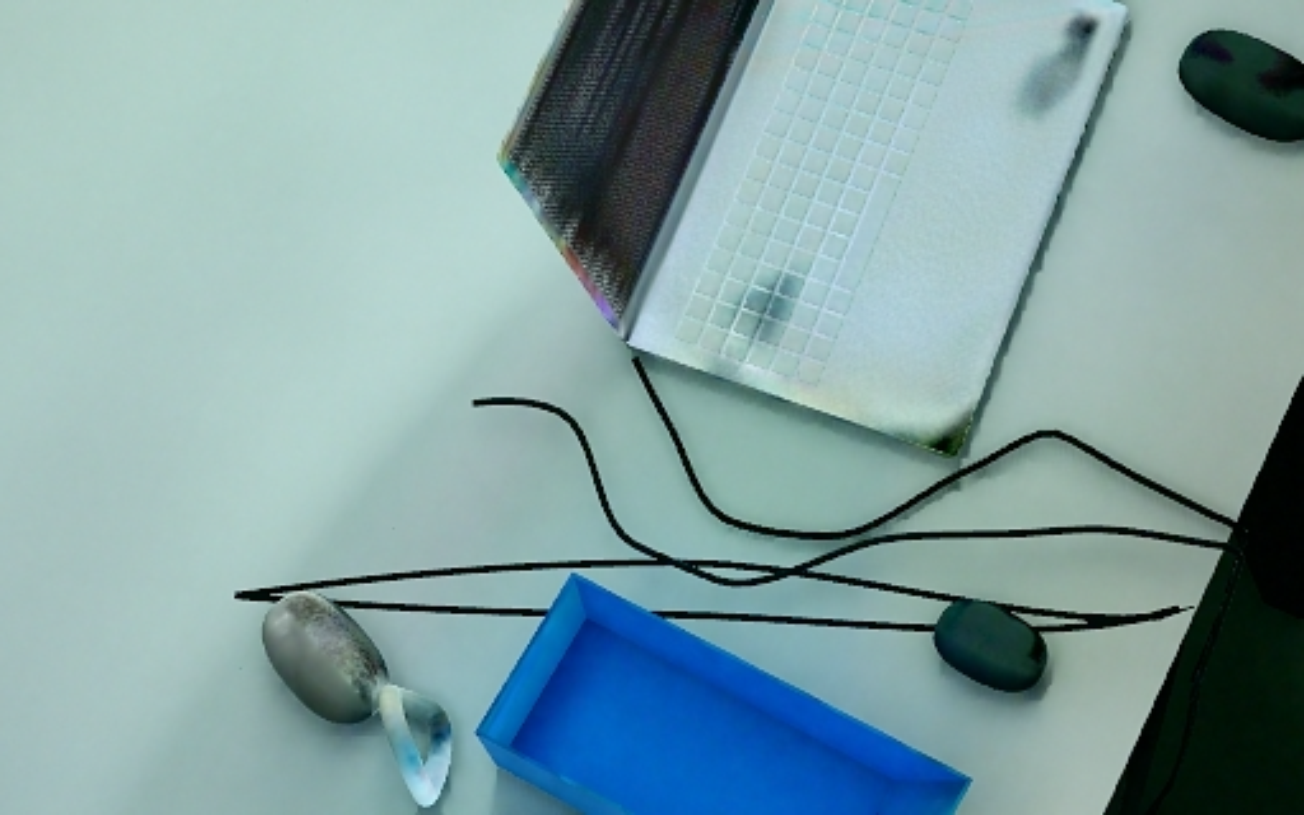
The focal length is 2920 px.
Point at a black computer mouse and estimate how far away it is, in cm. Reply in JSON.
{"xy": [1264, 100], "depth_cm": 200.1}
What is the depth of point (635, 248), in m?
1.963
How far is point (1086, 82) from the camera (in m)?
2.036
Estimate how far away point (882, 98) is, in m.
2.043
